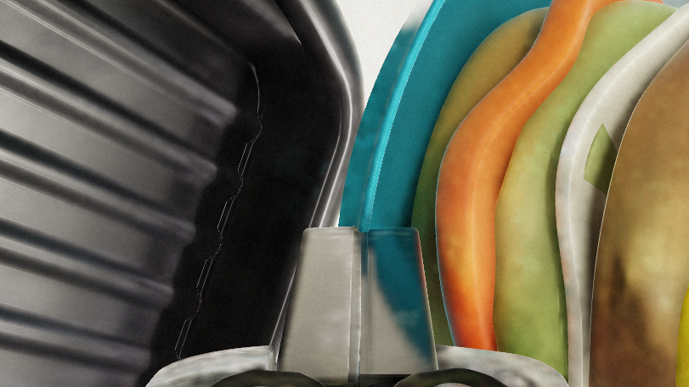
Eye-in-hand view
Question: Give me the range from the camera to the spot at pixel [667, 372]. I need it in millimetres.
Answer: approximately 107 mm

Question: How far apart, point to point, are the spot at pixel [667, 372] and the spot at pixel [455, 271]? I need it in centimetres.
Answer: approximately 3 cm

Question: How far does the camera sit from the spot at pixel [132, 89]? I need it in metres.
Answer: approximately 0.22 m

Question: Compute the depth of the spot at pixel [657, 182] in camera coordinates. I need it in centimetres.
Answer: approximately 11 cm

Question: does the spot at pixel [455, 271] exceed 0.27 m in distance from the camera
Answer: no

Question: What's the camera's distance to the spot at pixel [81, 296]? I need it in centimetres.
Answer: approximately 22 cm

